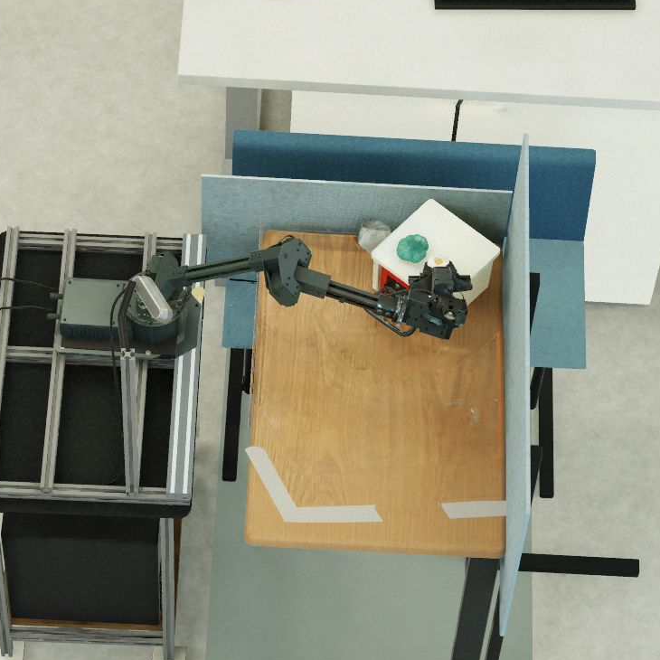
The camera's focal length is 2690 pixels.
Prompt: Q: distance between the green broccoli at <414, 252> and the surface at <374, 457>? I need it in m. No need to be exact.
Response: 0.3

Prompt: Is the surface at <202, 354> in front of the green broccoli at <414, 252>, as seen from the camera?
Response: Nope.

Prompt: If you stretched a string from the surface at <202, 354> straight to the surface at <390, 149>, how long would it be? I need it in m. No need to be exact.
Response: 0.7

